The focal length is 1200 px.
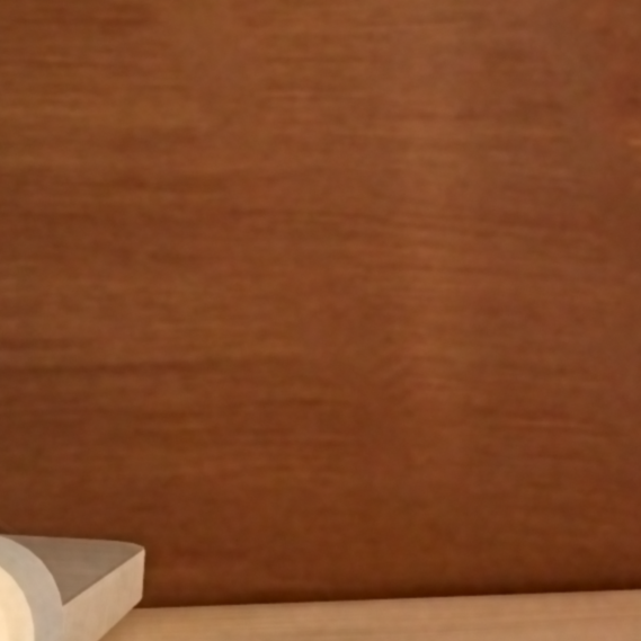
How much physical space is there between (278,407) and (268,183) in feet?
0.128

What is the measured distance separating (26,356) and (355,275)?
58 mm

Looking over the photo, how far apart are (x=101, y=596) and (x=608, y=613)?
0.252ft

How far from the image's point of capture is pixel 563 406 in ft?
0.681

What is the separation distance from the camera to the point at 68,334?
0.211m

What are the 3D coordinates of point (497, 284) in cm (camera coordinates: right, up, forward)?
(3.1, 0.6, 21.0)

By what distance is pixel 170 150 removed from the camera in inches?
8.38

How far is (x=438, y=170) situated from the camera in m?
0.211

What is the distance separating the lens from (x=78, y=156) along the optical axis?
21.3 centimetres

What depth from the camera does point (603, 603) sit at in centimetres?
19.2

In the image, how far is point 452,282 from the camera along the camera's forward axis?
210 millimetres

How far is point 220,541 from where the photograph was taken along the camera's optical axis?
0.680 feet

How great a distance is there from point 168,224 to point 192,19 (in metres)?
0.036

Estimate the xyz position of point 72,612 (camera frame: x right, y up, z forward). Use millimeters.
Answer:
(-29, -35, 144)

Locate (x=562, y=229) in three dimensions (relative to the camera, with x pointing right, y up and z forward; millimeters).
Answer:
(42, 16, 210)

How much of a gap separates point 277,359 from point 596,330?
56mm

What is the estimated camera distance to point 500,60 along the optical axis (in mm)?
213

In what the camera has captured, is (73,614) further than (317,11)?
No

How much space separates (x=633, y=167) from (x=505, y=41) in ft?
0.104
